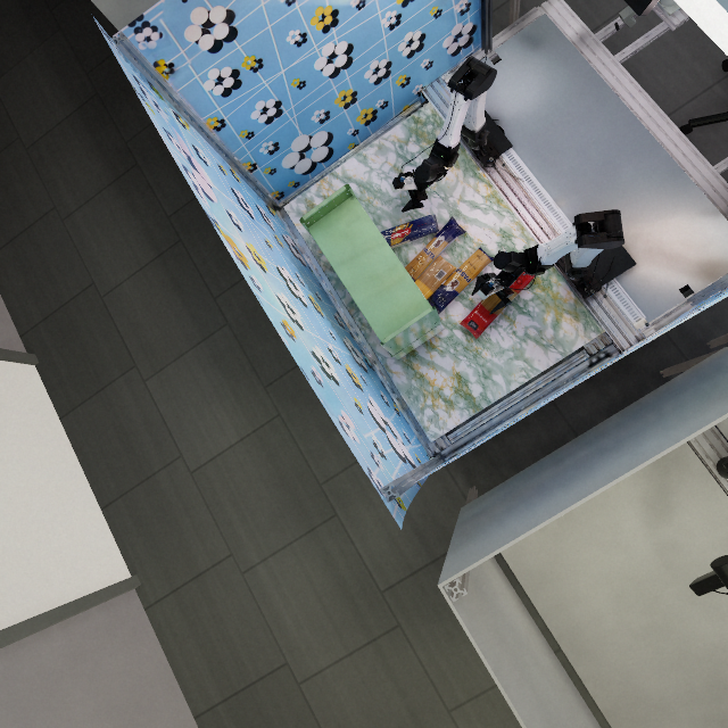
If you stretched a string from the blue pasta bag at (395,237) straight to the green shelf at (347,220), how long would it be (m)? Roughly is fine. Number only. 0.3
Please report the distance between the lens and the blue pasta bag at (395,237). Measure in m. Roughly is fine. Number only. 2.0
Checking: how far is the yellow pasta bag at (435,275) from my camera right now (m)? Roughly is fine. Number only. 1.9
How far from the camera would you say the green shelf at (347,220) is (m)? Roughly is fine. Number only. 1.8
